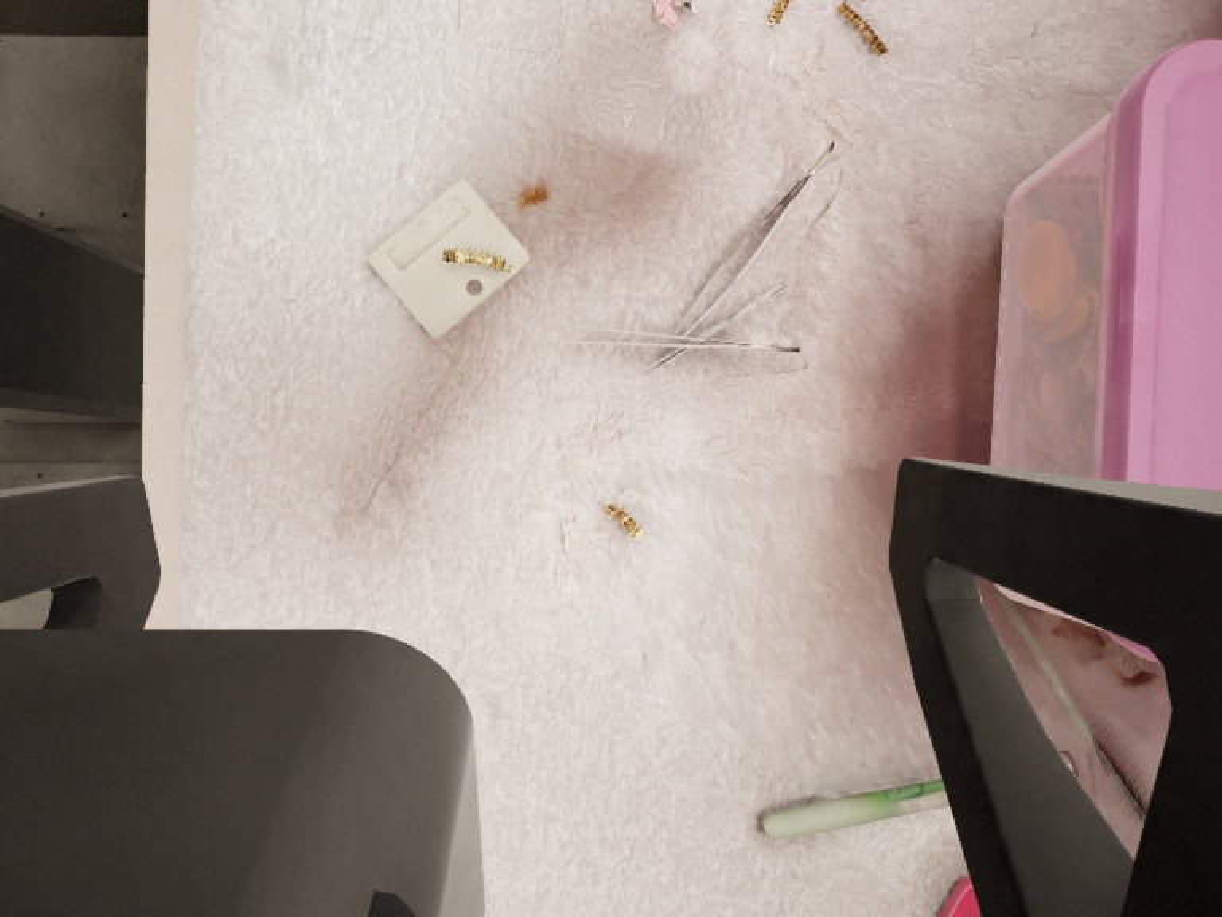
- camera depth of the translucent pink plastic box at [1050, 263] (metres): 0.374
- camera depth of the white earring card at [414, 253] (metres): 0.423
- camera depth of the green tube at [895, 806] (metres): 0.414
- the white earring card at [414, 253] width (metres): 0.048
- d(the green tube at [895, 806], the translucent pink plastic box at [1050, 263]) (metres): 0.202
